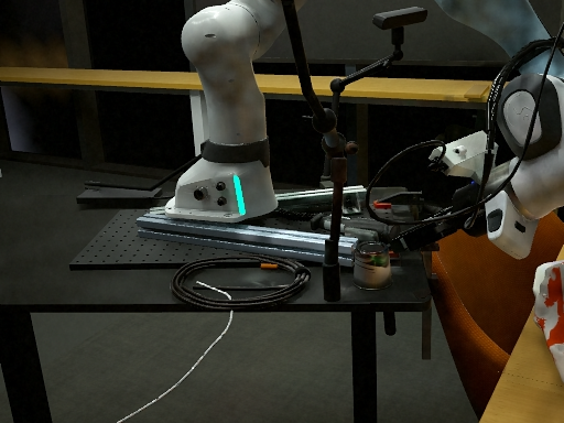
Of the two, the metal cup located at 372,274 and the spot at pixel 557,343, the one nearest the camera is the spot at pixel 557,343.
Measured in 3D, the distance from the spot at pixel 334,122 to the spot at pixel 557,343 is 0.420 m.
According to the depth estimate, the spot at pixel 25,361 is 1.524 m from the camera.
